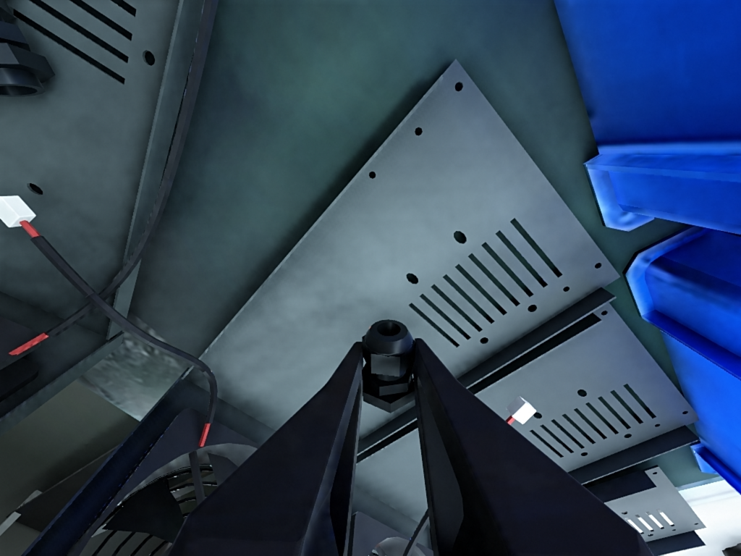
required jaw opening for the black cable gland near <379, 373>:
2.0 centimeters.
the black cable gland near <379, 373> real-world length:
3.5 centimeters.
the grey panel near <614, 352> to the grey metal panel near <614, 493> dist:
10.7 centimeters.
